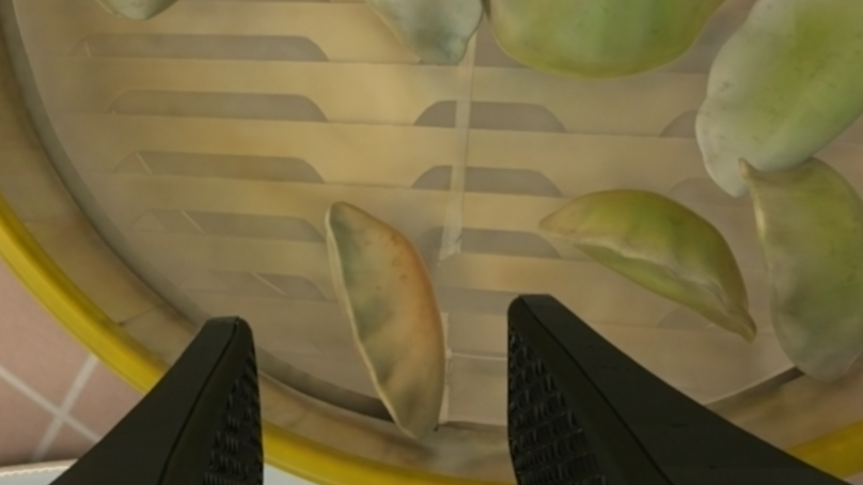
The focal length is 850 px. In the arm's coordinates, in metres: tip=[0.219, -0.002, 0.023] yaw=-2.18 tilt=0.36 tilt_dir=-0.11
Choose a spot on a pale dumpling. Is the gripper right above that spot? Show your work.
Pale dumpling: at (397, 365)
Spot straight below the gripper: (410, 281)
Gap right in the picture: about -0.004 m
Gap up in the picture: about -0.016 m
Picture right, in the arm's axes = (cos(yaw), sin(yaw)) = (cos(-2.18), sin(-2.18)) = (-0.572, -0.820)
Picture up, in the arm's axes = (-sin(yaw), cos(yaw)) = (0.820, -0.572)
Move = gap right * picture right + gap up * picture up = -0.004 * (-0.572, -0.820) + (-0.016) * (0.820, -0.572) = (-0.011, 0.012) m
Goal = tip + move = (0.219, -0.002) + (-0.011, 0.012) = (0.208, 0.010) m
Length of the move = sqrt((-0.011)^2 + 0.012^2) = 0.016 m
Lined up (within 0.02 m)? 0.016 < 0.02, so yes
